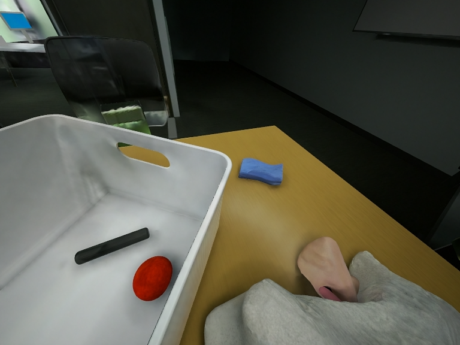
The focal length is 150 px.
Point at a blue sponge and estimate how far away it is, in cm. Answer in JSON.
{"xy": [252, 165], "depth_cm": 40.3}
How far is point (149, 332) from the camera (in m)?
0.186
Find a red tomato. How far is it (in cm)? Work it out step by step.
Pixel: (148, 272)
Edges: (136, 270), (168, 285)
Span in pixels = sqrt((168 - 136)^2 + (285 - 270)^2) = 35 px
Real span: about 4.6 cm
Depth = focal length * real span / span in pixels = 150 * 4.6 / 35 = 19.7 cm
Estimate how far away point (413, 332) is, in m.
0.146
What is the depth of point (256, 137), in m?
0.546
